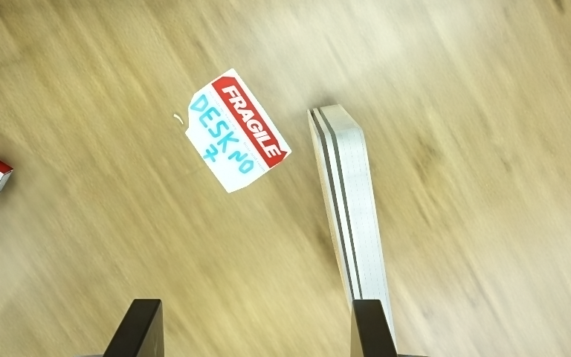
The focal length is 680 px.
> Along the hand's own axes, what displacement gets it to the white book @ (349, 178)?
Right: 1.1 inches, up: 1.1 inches and forward: 2.4 inches.
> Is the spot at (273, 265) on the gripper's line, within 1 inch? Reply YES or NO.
NO.
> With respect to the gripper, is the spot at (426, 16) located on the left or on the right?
Right.
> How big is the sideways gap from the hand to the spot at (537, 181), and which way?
Right: 5.2 inches.
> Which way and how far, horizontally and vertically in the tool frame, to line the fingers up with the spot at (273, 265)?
Right: 0.1 inches and down: 1.5 inches.
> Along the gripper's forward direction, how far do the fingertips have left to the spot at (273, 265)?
6.3 inches.
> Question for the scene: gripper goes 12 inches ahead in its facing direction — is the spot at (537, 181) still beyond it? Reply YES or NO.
NO.
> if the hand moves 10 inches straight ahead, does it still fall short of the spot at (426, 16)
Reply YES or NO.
NO.
